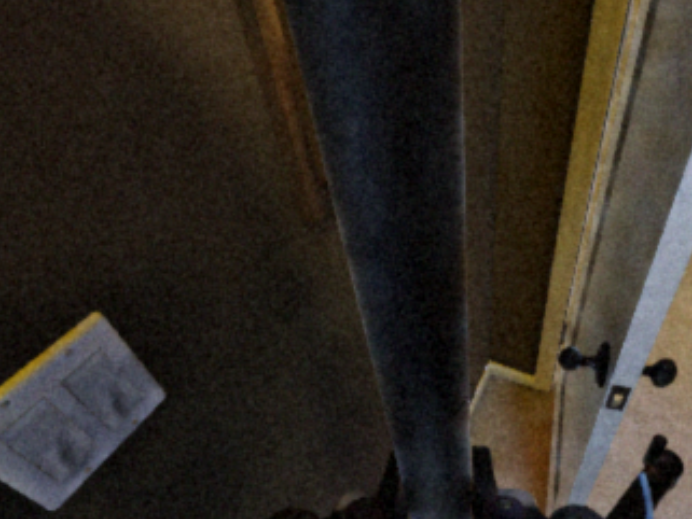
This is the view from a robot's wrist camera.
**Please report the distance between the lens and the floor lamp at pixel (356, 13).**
The floor lamp at pixel (356, 13) sits about 5.7cm away.

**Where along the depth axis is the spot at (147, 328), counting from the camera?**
Roughly 45.7cm.

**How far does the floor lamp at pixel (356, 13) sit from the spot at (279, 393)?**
It comes to 61.2cm.

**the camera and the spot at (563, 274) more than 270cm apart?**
no

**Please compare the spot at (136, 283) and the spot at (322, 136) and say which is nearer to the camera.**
Looks like the spot at (322, 136).

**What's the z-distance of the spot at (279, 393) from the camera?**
The depth is 63.2cm.

